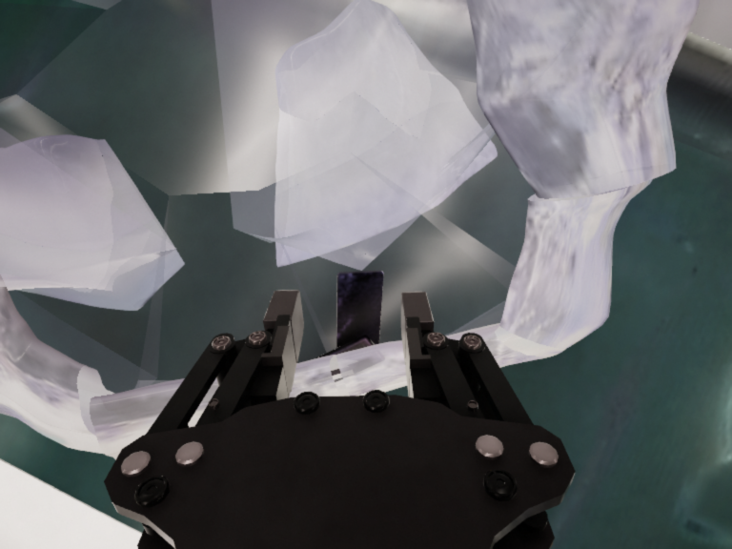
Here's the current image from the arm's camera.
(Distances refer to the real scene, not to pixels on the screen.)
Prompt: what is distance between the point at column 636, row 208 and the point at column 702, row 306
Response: About 2.0 inches.

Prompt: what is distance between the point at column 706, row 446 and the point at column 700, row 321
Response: About 2.1 inches.

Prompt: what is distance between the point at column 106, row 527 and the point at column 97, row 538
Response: About 0.2 inches.

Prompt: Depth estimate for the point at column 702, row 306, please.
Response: About 7.8 inches.

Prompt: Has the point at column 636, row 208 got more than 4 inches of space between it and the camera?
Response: Yep.

